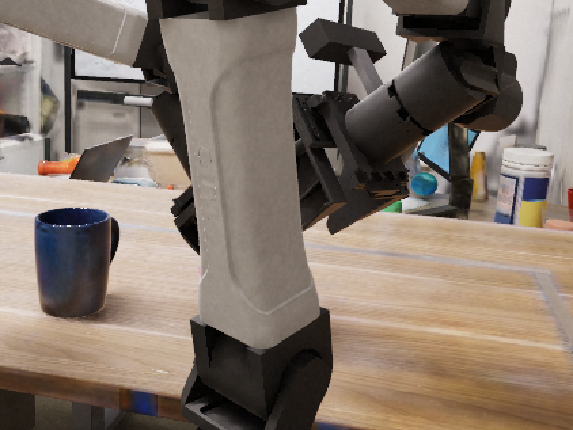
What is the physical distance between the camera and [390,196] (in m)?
0.62

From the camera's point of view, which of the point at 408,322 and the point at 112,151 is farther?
the point at 112,151

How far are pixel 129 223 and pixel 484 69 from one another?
28.86 inches

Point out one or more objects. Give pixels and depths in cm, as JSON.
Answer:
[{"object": "laptop", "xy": [93, 162], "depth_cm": 163.1}, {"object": "dark blue cup", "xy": [67, 247], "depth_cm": 73.4}]

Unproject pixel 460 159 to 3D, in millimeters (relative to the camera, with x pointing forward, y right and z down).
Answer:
(1520, 383, -124)

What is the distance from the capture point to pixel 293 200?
0.42 meters

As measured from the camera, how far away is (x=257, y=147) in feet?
1.26

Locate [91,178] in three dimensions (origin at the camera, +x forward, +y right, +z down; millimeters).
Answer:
(1699, -483, -92)

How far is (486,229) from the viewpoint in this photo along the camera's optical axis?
47.84 inches

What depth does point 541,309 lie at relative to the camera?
34.28 inches

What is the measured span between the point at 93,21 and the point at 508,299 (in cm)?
60.9

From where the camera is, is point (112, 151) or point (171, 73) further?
point (112, 151)

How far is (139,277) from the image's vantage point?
90.0 centimetres

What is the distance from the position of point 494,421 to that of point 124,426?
1.76m

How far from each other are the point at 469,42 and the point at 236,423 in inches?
13.28

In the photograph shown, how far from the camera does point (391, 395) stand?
0.65 metres

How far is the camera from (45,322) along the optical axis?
75.6 cm

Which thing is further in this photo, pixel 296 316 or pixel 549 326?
pixel 549 326
